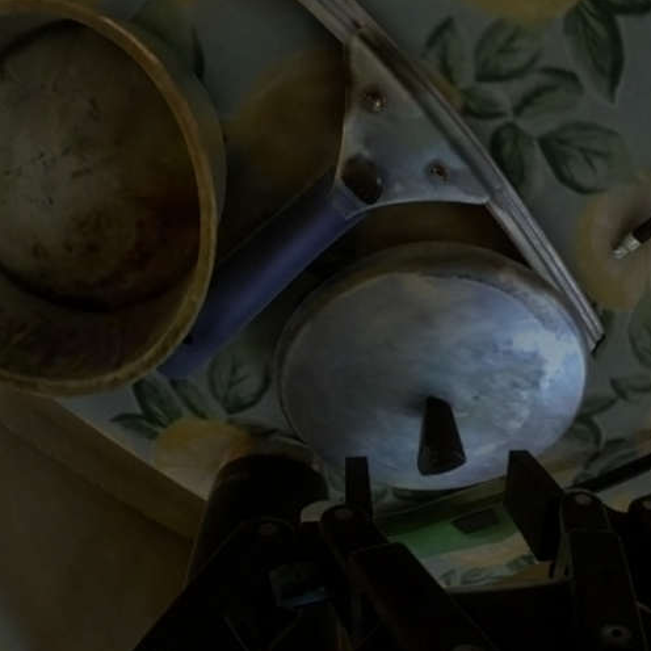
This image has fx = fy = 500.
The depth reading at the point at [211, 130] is 18.0 centimetres.
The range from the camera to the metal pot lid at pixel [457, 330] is 20.6 centimetres.
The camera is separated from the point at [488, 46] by 17.4 centimetres.
